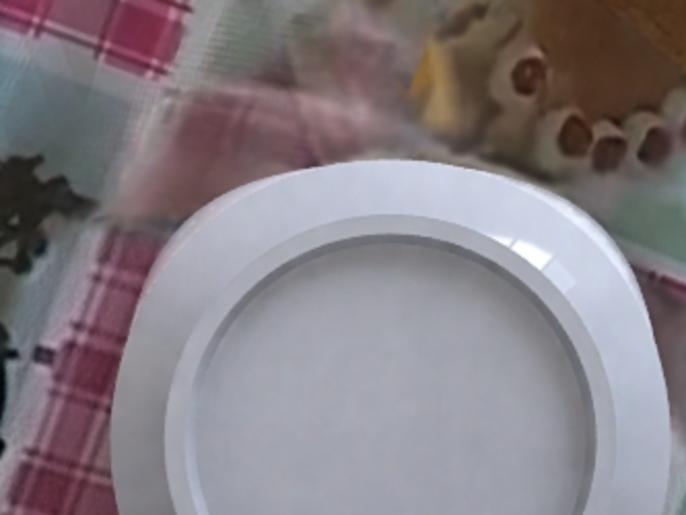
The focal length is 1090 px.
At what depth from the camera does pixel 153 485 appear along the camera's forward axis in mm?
167

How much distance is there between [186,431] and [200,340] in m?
0.01

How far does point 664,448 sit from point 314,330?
0.06 metres

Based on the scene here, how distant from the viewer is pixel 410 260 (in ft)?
0.55

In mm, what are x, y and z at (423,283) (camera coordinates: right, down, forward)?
(12, 4, 168)

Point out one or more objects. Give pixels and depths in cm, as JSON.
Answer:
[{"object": "white square bowl", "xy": [462, 361], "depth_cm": 16.6}]

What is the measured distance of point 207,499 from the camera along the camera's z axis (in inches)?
6.47

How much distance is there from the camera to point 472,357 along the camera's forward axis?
0.17 m

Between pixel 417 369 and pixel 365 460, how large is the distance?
1.6cm

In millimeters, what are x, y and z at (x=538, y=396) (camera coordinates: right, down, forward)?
(30, 21, 164)

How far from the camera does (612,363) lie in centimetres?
16.6

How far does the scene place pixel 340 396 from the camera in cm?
16.6

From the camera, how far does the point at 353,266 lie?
16.9 cm

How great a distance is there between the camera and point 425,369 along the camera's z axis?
166 mm

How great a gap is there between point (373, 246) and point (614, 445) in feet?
0.16
